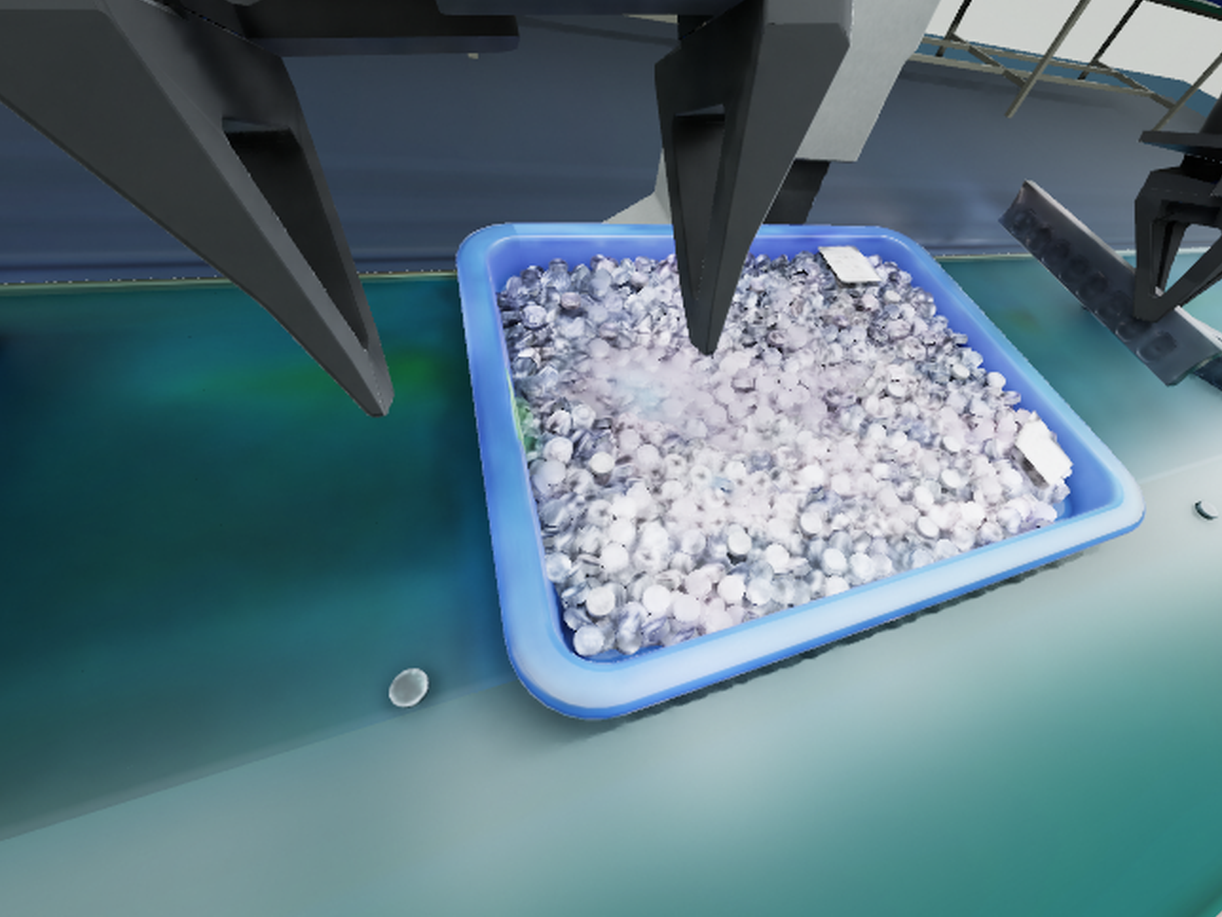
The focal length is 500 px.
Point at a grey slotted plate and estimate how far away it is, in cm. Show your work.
Pixel: (1061, 230)
Edges: (1009, 206), (1199, 368)
Size in the image = sqrt((1199 - 1009)**2 + (368 - 206)**2) = 250 px
Real size ~ 18.2 cm
Distance from the camera = focal length * real size / size in the image = 500 * 18.2 / 250 = 36.4 cm
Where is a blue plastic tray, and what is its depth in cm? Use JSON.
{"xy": [674, 671], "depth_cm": 17.2}
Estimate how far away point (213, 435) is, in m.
0.217
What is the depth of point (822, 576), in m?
0.227
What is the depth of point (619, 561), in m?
0.211
